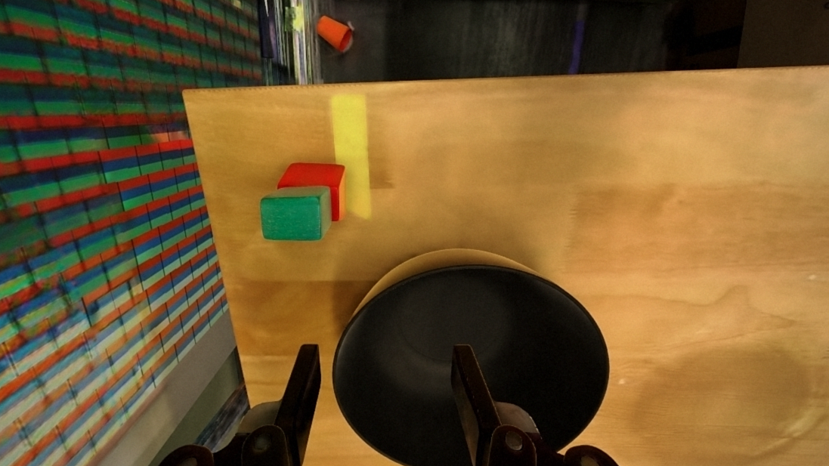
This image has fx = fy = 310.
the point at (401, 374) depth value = 10.6 in.
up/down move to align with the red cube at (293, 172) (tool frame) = 2.5 in up.
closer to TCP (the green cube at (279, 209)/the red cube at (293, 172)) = The green cube.
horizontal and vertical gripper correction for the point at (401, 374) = 0.6 in right / 4.4 in down.
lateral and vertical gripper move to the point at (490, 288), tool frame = 3.3 in right / 1.2 in down.
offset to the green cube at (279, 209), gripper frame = 2.2 in left / 2.1 in up / 1.8 in forward.
